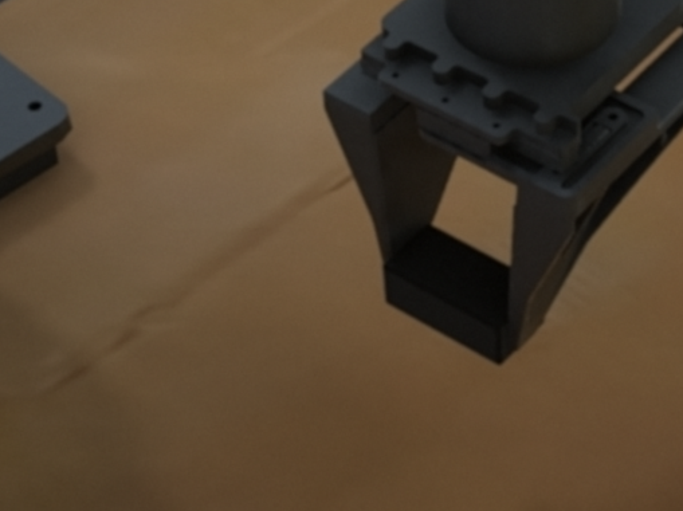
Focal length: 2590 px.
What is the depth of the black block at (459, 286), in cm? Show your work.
Physical size ~ 3.1 cm
Endpoints: (435, 331), (480, 250)
Size in pixels = sqrt((480 - 435)**2 + (331 - 250)**2) = 93 px
Depth = focal length * physical size / size in pixels = 2590 * 3.1 / 93 = 86.3 cm
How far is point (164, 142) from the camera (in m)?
1.049
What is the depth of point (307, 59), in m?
1.084
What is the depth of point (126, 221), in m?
1.015
